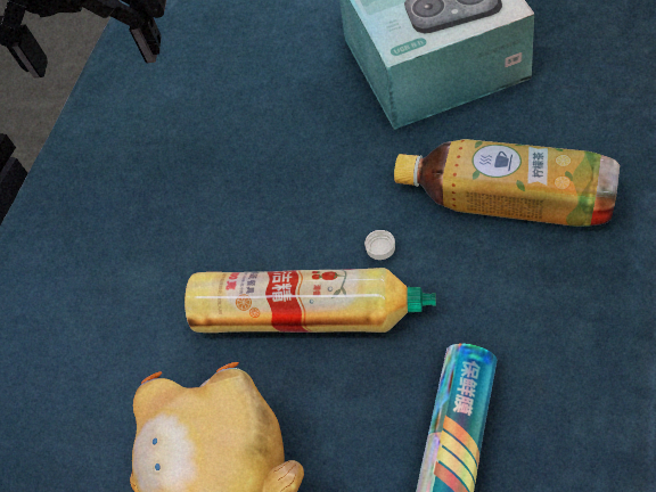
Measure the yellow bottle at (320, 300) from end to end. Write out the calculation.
Actual span ≈ 20.6 cm
Endpoints: (184, 300), (406, 300)
Apparent span = 406 − 184 = 222 px
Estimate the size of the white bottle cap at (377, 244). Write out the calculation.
Actual span ≈ 2.9 cm
Endpoints: (365, 244), (395, 244)
Apparent span = 395 − 365 = 30 px
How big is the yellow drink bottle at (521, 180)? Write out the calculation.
Actual span ≈ 18.9 cm
Endpoints: (414, 167), (617, 193)
Apparent span = √((617 − 414)² + (193 − 167)²) = 205 px
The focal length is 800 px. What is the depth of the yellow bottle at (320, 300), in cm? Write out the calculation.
Distance from the camera = focal length × actual span / apparent span = 800 × 20.6 / 222 = 74.2 cm
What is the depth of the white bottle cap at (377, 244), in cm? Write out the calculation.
Distance from the camera = focal length × actual span / apparent span = 800 × 2.9 / 30 = 77.3 cm
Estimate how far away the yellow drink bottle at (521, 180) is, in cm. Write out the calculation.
Distance from the camera = focal length × actual span / apparent span = 800 × 18.9 / 205 = 73.8 cm
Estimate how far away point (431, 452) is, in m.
0.647
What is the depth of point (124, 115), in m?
0.986
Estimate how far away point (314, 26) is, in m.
1.007
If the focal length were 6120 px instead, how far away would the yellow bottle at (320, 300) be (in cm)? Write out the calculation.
Distance from the camera = focal length × actual span / apparent span = 6120 × 20.6 / 222 = 567.9 cm
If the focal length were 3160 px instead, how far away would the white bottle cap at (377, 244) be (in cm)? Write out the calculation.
Distance from the camera = focal length × actual span / apparent span = 3160 × 2.9 / 30 = 305.5 cm
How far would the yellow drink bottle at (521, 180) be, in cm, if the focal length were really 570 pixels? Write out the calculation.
Distance from the camera = focal length × actual span / apparent span = 570 × 18.9 / 205 = 52.6 cm
